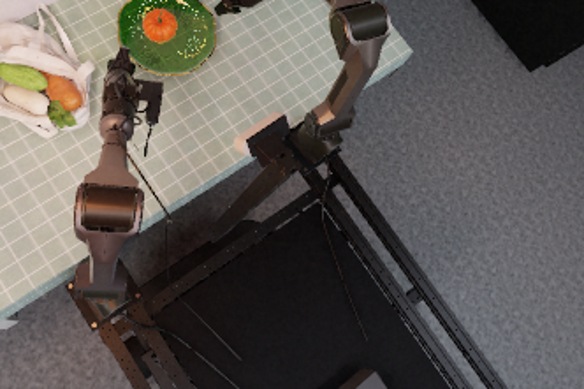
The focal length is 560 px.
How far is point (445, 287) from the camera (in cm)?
216.0
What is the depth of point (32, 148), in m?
1.270
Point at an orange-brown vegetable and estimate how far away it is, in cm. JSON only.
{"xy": [73, 101], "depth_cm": 123.4}
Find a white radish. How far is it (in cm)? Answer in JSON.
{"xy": [41, 106], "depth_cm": 123.1}
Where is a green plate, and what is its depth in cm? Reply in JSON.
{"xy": [155, 57], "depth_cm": 139.7}
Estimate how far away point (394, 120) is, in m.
2.354
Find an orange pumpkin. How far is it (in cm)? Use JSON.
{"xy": [157, 20], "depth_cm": 137.8}
